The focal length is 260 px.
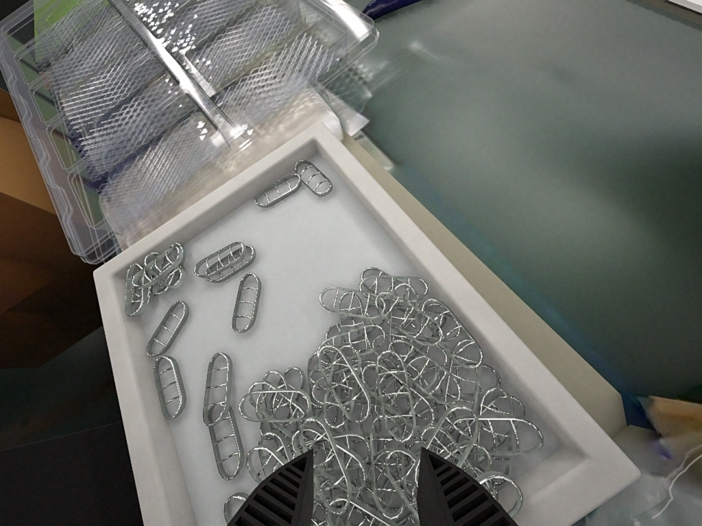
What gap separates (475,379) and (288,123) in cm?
35.0

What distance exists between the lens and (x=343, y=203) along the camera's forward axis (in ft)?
0.836

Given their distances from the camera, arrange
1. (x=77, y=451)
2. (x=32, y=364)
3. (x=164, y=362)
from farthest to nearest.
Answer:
(x=32, y=364) → (x=77, y=451) → (x=164, y=362)

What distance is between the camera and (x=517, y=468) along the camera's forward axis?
0.540ft

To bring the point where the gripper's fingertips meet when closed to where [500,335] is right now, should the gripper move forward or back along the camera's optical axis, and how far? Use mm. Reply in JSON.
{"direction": "forward", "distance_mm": 81}

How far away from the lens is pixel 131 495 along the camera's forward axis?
13.19 inches

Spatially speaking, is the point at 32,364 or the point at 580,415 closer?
the point at 580,415

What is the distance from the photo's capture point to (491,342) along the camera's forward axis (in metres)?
0.174

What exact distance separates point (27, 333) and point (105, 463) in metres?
0.575

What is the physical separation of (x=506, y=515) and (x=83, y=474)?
49.1cm

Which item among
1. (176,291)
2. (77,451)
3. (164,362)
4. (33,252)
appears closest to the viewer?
(164,362)

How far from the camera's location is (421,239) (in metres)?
0.207

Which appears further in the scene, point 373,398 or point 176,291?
point 176,291

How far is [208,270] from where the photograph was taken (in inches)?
9.96

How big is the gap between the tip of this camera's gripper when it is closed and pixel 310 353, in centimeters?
12.7

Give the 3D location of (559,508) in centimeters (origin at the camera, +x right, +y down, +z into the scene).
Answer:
(11.4, 13.4, 14.1)

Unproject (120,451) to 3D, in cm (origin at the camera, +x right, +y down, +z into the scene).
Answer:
(-33.3, 27.3, 37.2)

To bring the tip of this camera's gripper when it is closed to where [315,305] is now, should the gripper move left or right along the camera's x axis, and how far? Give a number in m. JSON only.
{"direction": "left", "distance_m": 0.037}

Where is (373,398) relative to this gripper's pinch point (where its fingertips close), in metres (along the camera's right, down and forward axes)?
(0.011, 0.020, 0.092)

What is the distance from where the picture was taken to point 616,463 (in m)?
0.143

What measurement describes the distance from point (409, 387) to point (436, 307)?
6.6 centimetres

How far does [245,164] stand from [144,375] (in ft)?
0.834

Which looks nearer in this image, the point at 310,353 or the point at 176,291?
the point at 310,353

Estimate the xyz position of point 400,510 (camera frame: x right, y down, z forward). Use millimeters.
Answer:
(29, 146, 152)

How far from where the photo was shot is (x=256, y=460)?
0.196 meters

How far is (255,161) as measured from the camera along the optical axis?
33.2 cm

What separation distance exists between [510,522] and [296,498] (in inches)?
2.30
